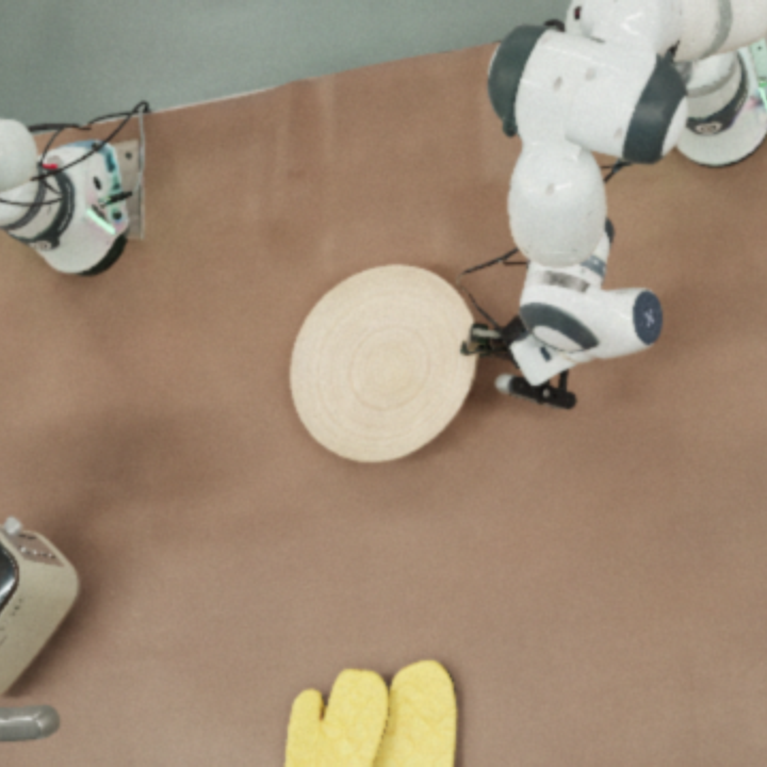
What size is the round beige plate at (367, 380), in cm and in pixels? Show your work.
Actual span ≈ 29.8 cm
Edges: (312, 434), (455, 290)
Span in the image = sqrt((455 - 312)^2 + (434 - 290)^2) = 203 px
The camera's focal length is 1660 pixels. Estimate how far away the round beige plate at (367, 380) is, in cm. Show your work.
Depth = focal length * actual span / span in the image = 1660 * 29.8 / 203 = 243.7 cm
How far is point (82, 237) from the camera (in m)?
2.621
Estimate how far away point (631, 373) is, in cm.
232.6
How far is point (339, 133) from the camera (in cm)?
259.3
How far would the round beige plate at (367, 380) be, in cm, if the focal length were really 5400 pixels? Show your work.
Depth = focal length * actual span / span in the image = 5400 * 29.8 / 203 = 792.7 cm
